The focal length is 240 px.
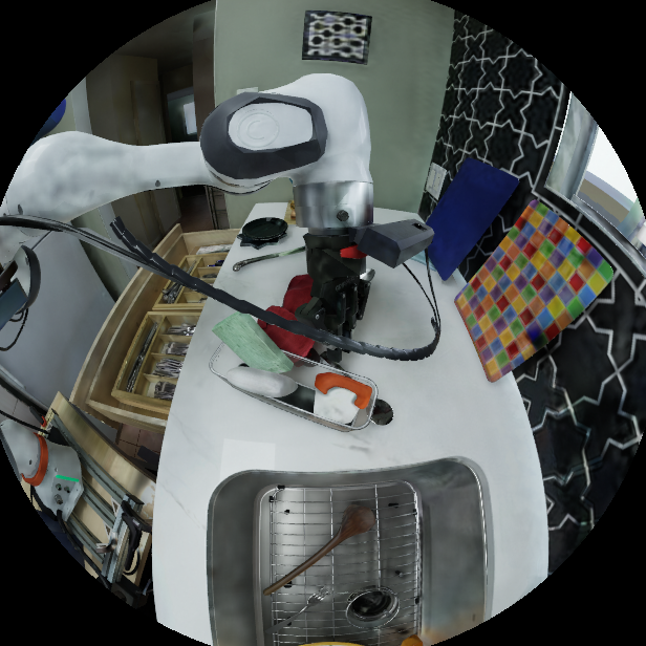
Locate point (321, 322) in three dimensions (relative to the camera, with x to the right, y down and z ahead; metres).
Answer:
(-0.002, -0.001, 0.259)

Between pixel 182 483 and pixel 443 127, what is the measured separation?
1115 millimetres

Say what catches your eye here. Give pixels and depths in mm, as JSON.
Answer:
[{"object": "sink rack", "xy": [271, 512], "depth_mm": 371}, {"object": "green sponge", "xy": [251, 341], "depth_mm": 295}, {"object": "thin blue cutting board", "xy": [452, 223], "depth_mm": 511}, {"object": "wooden cutlery tray", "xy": [146, 374], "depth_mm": 487}, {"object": "colourful patterned board", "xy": [516, 294], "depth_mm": 331}]

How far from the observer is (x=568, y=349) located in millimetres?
236

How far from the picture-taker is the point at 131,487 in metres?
0.33

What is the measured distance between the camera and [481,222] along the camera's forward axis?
41.4 centimetres

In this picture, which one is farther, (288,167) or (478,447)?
(478,447)

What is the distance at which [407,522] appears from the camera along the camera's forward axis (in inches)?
15.07

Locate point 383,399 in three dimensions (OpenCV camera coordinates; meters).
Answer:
(0.094, 0.118, 0.344)

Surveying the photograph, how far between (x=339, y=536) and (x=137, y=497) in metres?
0.47

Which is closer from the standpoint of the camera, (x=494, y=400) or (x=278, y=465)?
(x=278, y=465)

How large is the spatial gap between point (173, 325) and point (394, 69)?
1106 millimetres

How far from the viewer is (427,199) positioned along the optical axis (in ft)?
2.43

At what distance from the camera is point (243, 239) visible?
0.60 metres

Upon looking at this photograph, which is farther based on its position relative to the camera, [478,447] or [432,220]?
[432,220]

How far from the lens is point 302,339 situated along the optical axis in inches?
13.40

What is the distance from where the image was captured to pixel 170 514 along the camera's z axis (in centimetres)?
19.7

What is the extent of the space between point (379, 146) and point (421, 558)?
120.2 cm
